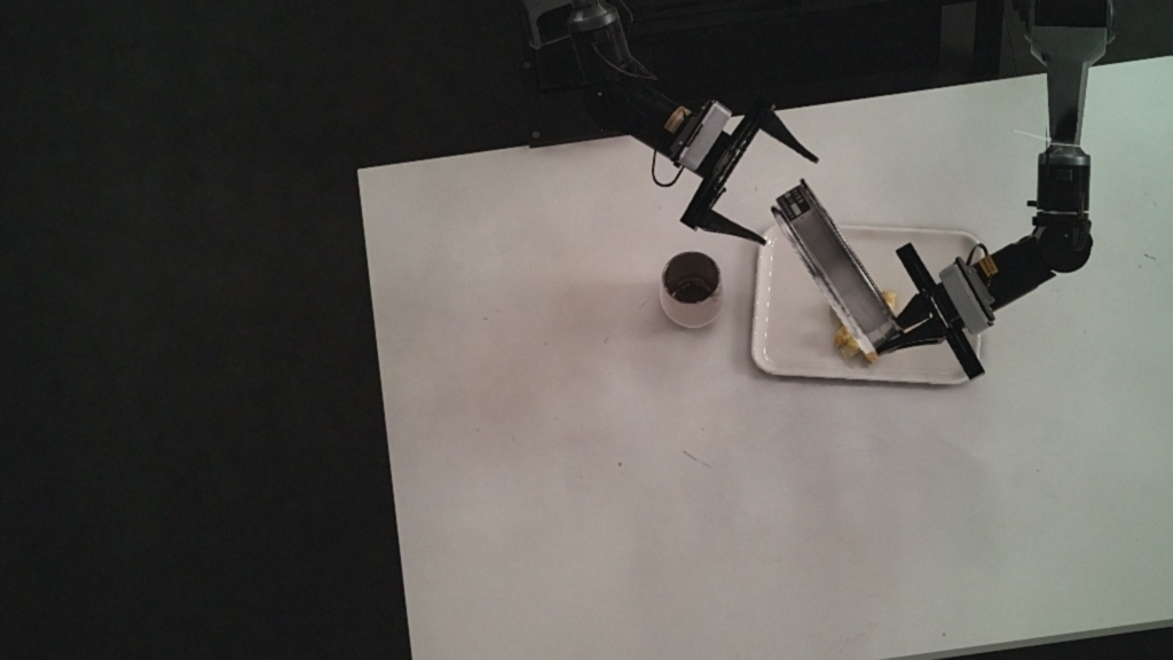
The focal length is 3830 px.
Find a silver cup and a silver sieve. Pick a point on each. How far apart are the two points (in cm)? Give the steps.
Silver cup: pixel (681, 289), depth ≈ 443.4 cm
Silver sieve: pixel (861, 298), depth ≈ 410.9 cm
Gap in the image plane ≈ 18.6 cm
Depth gap = 443.4 - 410.9 = 32.5 cm
Straight-line distance = sqrt(gap in the image plane^2 + depth gap^2) = sqrt(18.6^2 + 32.5^2) = 37.4 cm
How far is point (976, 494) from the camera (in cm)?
431.6
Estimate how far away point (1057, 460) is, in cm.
432.7
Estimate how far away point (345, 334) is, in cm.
527.5
